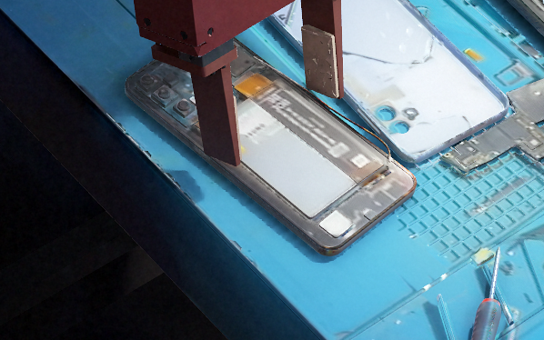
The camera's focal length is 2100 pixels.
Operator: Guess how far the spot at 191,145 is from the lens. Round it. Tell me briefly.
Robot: Depth: 113 centimeters.
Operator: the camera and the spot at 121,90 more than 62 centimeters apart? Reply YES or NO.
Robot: YES
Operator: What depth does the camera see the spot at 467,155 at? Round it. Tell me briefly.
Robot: I'd say 114 centimeters.
